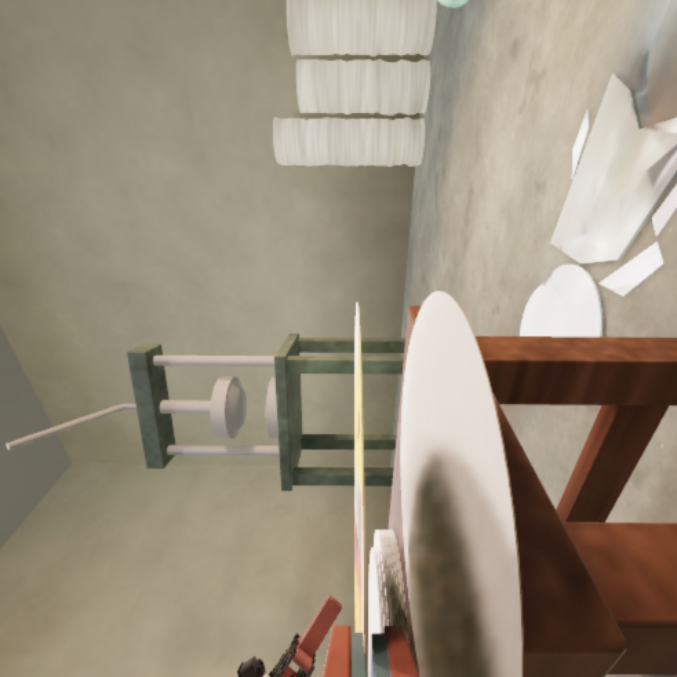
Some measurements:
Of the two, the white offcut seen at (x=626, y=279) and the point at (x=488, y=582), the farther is the white offcut seen at (x=626, y=279).
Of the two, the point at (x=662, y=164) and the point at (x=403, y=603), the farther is the point at (x=662, y=164).
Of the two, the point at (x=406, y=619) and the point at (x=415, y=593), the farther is the point at (x=406, y=619).
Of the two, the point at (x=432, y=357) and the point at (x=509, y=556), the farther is the point at (x=432, y=357).
